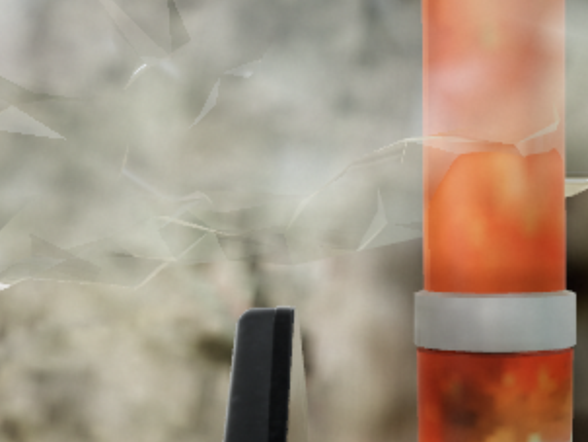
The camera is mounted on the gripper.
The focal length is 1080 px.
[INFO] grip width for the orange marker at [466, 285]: 16mm
